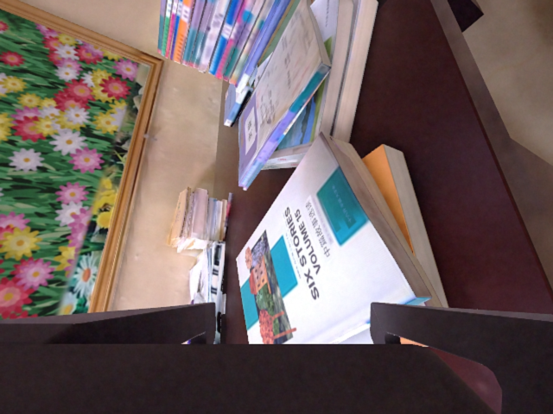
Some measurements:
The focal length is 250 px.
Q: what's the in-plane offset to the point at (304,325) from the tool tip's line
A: 1.8 cm to the right; 6.6 cm down
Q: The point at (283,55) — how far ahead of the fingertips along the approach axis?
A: 29.4 cm
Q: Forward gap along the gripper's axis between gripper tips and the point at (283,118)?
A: 23.7 cm
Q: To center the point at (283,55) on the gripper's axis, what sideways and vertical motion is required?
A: 0.4 cm to the right; 26.3 cm up
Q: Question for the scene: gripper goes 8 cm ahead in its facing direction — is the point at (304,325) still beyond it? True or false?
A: true
